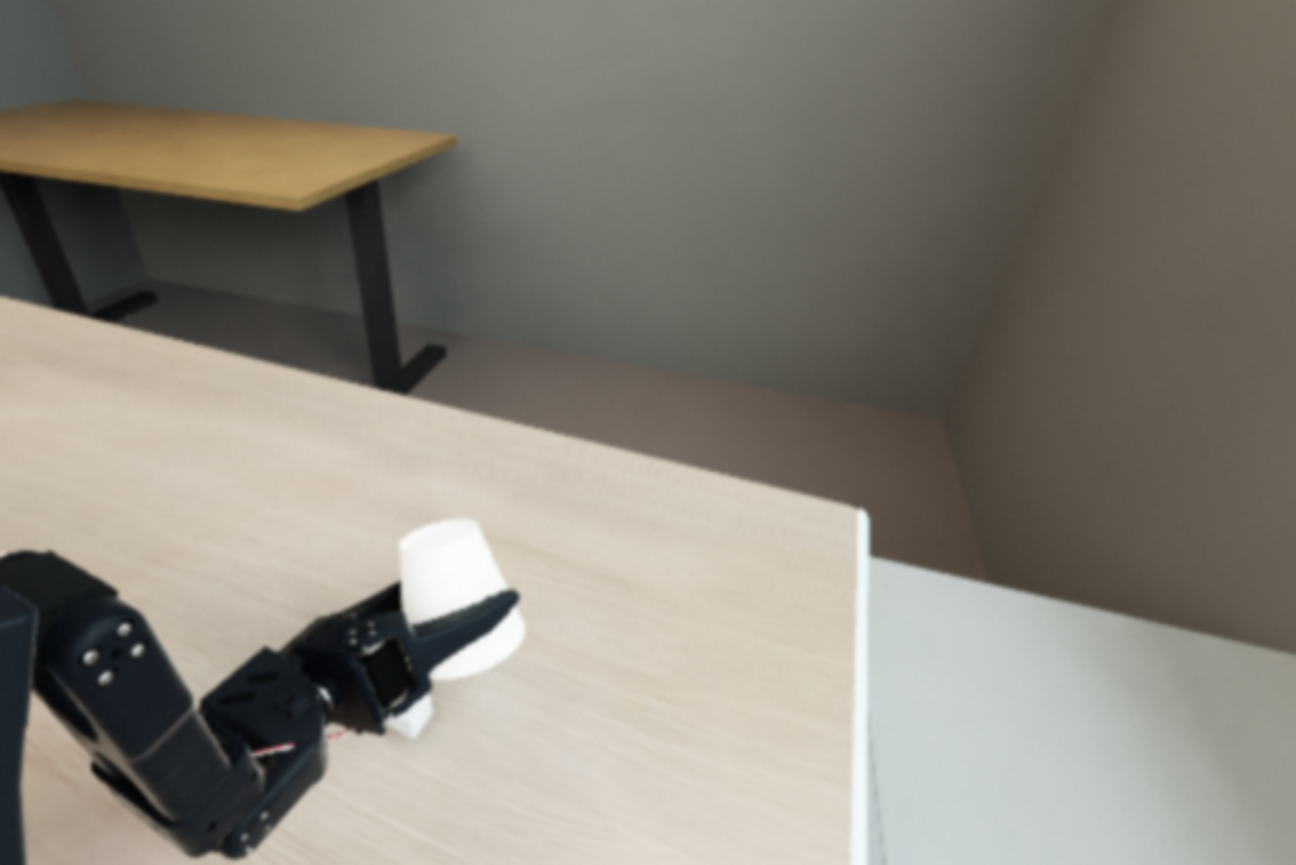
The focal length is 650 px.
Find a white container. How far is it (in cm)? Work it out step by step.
Location: (429, 559)
Opposite edges: (401, 584), (489, 549)
Size in pixels = √((489 − 401)² + (584 − 549)²) = 95 px
True size ≈ 5.2 cm
Depth = focal length × true size ÷ size in pixels = 650 × 5.2 ÷ 95 = 35.6 cm
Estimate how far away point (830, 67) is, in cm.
166.8
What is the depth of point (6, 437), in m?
0.63
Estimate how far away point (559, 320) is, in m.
2.31
